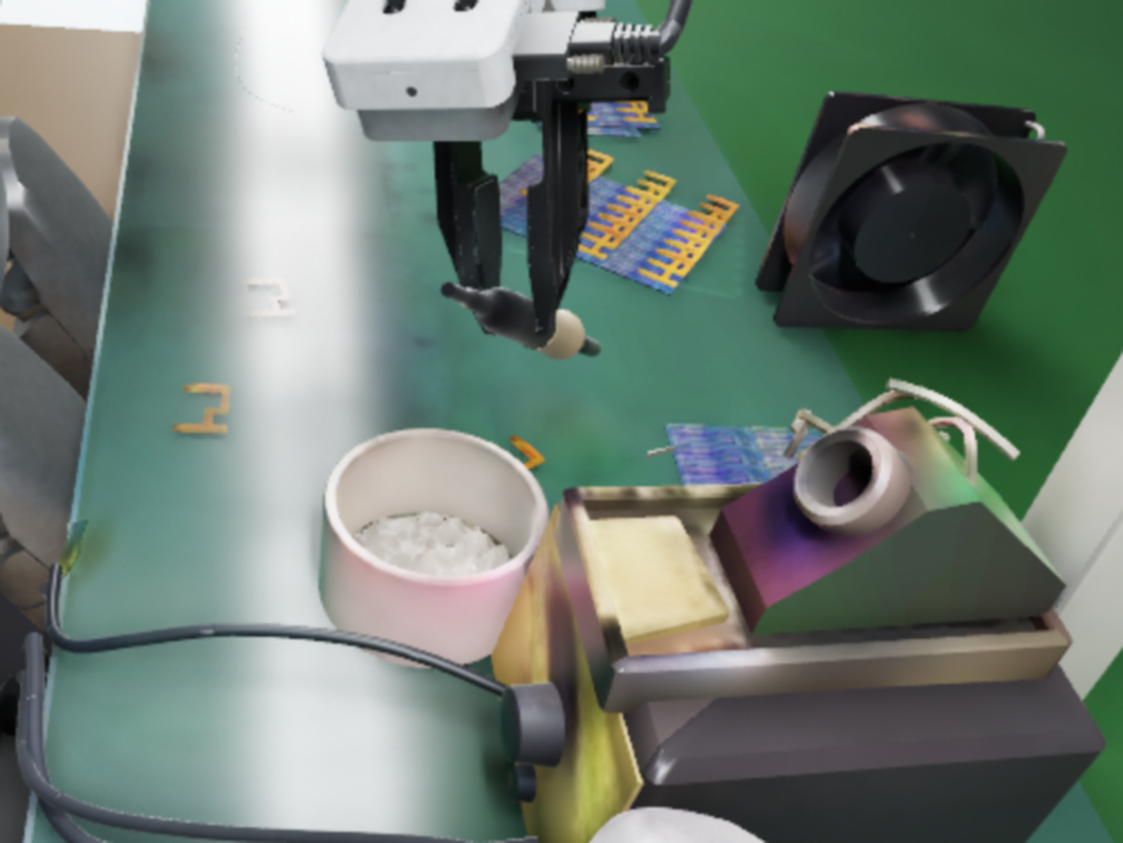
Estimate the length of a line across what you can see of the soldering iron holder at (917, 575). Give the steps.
Physical span ≈ 13.5 cm
Edge pixels: (560, 562), (1021, 524)
Span in the image = √((1021 - 560)² + (562 - 524)²) = 463 px
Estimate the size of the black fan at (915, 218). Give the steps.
Physical span ≈ 13.2 cm
Edge pixels: (782, 205), (1026, 229)
Span in the image = √((1026 - 782)² + (229 - 205)²) = 245 px
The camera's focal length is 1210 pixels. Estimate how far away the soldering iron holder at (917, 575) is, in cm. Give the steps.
Distance = focal length × physical span / span in the image = 1210 × 13.5 / 463 = 35.3 cm
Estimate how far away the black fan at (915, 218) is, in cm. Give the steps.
Distance = focal length × physical span / span in the image = 1210 × 13.2 / 245 = 65.2 cm
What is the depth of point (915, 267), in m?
0.668
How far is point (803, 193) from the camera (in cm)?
64.4
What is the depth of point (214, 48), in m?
0.831
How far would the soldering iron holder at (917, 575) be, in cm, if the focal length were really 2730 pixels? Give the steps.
Distance = focal length × physical span / span in the image = 2730 × 13.5 / 463 = 79.6 cm
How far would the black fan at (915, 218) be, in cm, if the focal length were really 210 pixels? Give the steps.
Distance = focal length × physical span / span in the image = 210 × 13.2 / 245 = 11.3 cm
